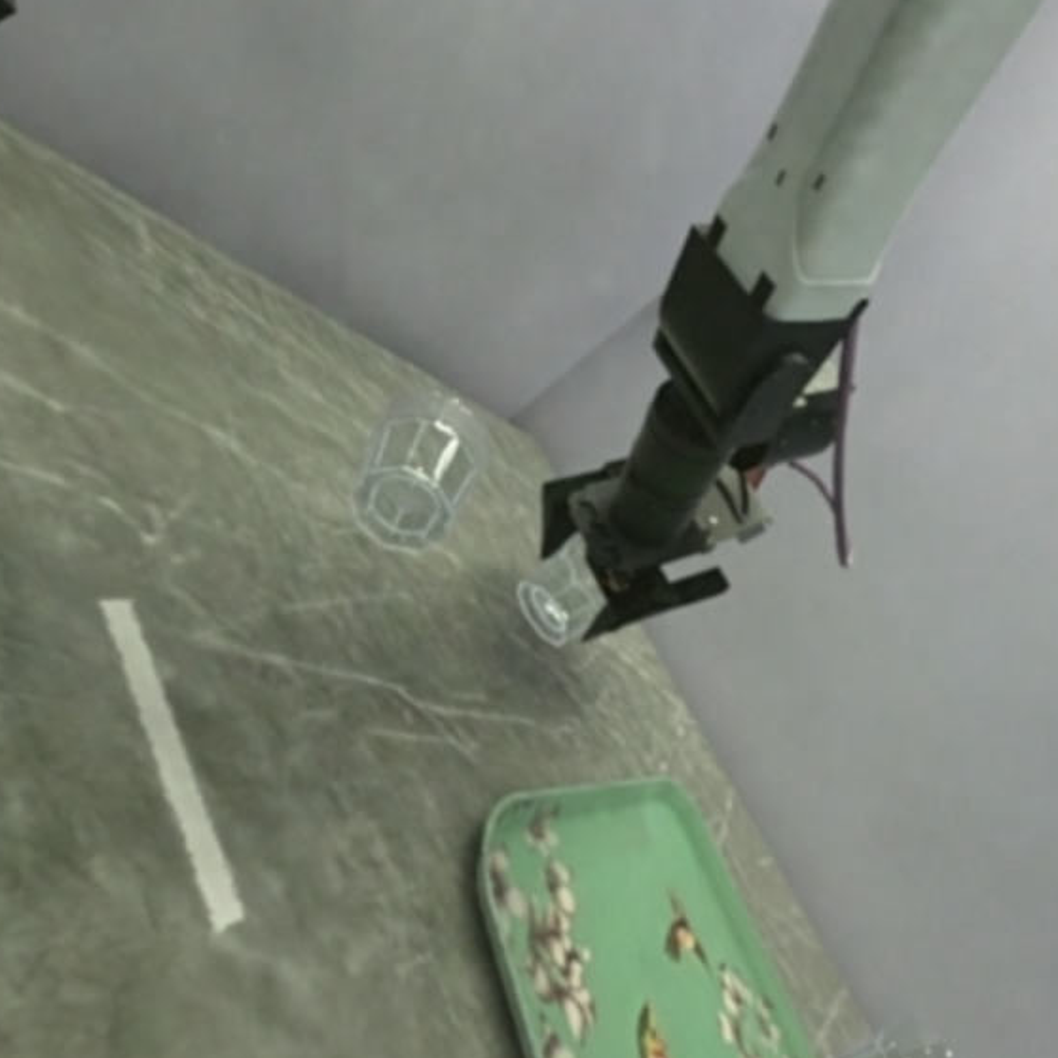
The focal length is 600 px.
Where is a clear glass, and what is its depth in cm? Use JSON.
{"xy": [427, 465], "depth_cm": 36.6}
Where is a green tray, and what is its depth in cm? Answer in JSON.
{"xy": [651, 945], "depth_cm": 38.7}
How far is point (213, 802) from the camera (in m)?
0.214
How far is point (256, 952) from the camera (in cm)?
19.9
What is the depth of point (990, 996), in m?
0.618
